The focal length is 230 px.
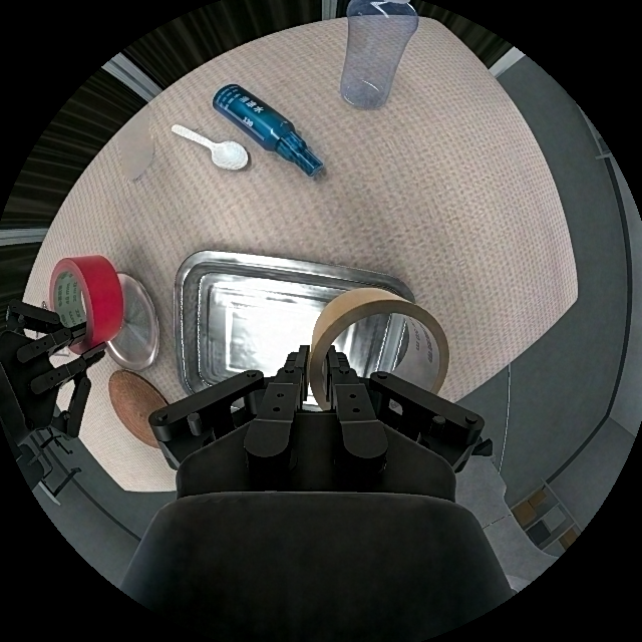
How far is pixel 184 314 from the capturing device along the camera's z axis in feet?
0.733

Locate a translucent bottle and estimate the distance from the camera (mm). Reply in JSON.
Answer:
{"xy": [359, 79], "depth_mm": 132}

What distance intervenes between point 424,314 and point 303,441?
0.321ft

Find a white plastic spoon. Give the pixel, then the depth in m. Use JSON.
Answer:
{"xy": [235, 156], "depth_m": 0.196}

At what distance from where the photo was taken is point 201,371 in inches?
10.15

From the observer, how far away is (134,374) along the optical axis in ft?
0.841

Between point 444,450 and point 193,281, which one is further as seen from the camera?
point 193,281

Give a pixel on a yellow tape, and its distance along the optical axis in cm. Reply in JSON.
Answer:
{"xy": [424, 367], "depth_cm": 15.4}

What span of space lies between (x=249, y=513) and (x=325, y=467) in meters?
0.040

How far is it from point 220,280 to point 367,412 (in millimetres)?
215

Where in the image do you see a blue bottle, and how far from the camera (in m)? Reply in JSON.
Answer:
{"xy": [262, 116], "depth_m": 0.153}

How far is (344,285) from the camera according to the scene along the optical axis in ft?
0.741

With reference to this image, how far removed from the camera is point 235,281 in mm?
231

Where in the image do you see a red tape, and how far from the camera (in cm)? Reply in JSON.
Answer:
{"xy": [106, 306], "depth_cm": 15.4}

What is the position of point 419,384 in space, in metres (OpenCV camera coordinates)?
(0.071, 0.046, 0.153)

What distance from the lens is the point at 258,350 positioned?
0.251m

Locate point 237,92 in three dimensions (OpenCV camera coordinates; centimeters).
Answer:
(-8.6, -23.4, 14.3)

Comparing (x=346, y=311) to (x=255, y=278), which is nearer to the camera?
(x=346, y=311)

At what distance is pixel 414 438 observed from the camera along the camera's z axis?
0.084m

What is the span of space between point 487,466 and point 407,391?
38.4cm

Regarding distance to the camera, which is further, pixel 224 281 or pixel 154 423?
pixel 224 281

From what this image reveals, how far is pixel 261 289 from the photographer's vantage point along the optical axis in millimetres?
234
